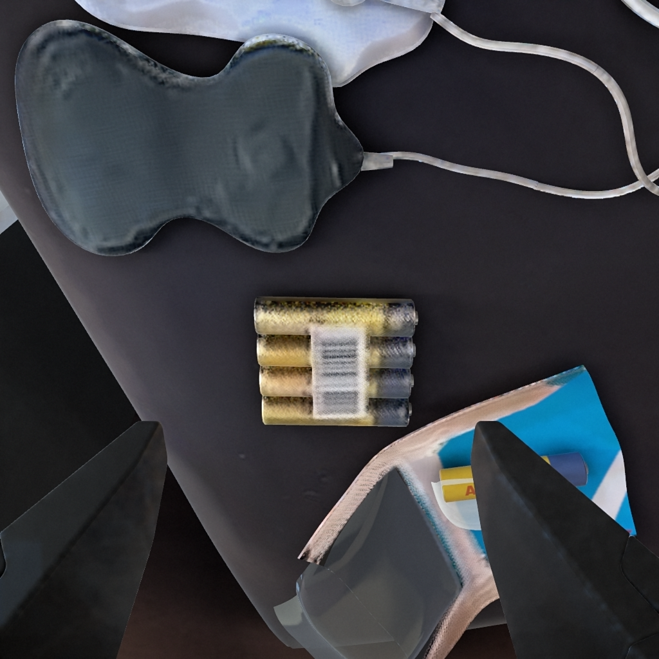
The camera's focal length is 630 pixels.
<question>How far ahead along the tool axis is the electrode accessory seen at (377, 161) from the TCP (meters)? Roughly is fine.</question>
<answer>0.06 meters</answer>
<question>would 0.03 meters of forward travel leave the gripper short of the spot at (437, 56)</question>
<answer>yes</answer>
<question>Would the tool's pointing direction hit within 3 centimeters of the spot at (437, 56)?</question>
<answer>no</answer>
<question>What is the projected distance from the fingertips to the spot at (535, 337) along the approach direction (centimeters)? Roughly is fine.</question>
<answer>6 centimeters</answer>
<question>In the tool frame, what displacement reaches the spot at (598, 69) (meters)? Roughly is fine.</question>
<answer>right by 0.05 meters, up by 0.06 meters, forward by 0.04 meters</answer>
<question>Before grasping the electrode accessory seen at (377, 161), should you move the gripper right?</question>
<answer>yes</answer>
